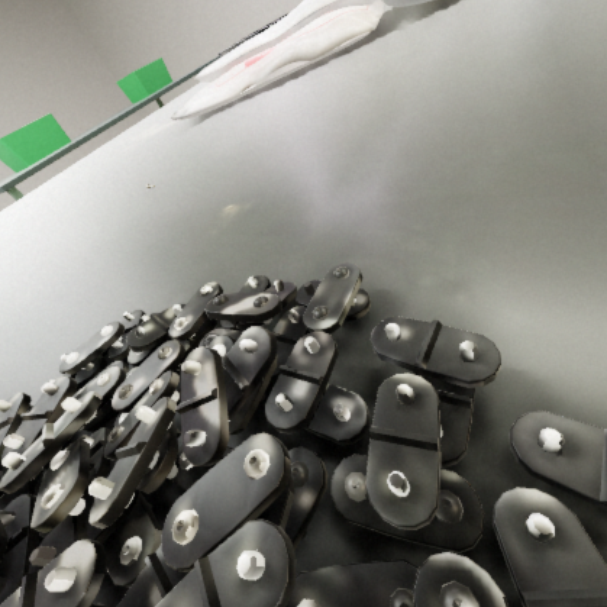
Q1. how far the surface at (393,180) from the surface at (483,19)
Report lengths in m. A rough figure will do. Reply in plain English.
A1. They're about 0.22 metres apart.

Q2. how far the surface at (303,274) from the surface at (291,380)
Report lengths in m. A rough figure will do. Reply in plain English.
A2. They're about 0.05 metres apart.

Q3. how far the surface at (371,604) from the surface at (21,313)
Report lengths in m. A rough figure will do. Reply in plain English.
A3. They're about 0.22 metres apart.

